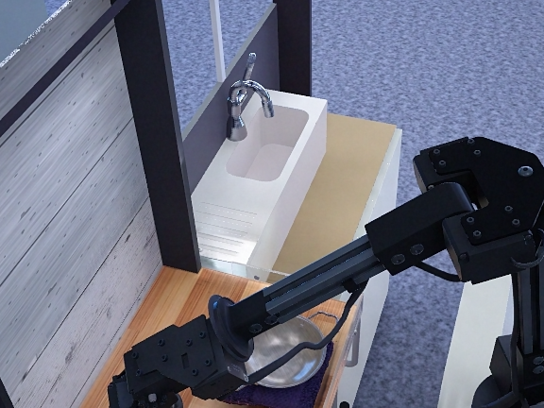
- pixel (535,192) depth estimate (feet): 1.6
- pixel (501,42) depth estimate (feet): 7.6
- pixel (486,226) depth estimate (feet): 1.6
